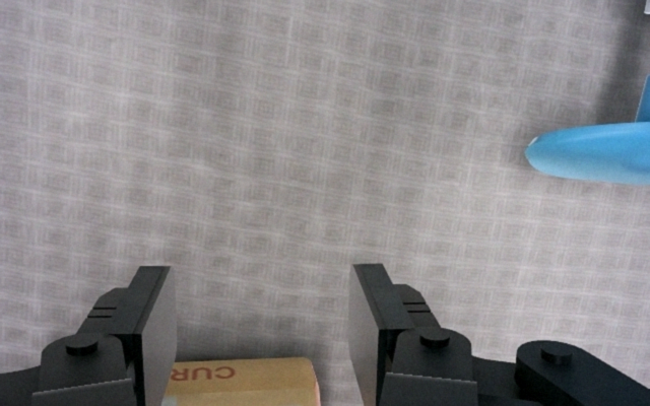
(1) Is the spot at x=478, y=139 positioned less than 20 centimeters from the arm's fingertips? Return a boolean.
Solution: true
(2) Should the hand be moved left or right to match up with the spot at x=430, y=132? Tell me briefly.
Solution: Right, that's it.
(3) Please tell me how far I should go up or down in the gripper frame to center on the spot at x=289, y=11. Answer in cm. Tell me briefly.
Solution: The spot at x=289, y=11 is 6.4 centimeters up.
(4) Moving forward 4 centimeters along where it's aimed, does the hand stay short of the spot at x=430, y=132? Return a boolean.
Solution: true
(5) Is the spot at x=289, y=11 still farther away than 2.5 centimeters along the line the tool tip is pointing? Return a boolean.
Solution: true
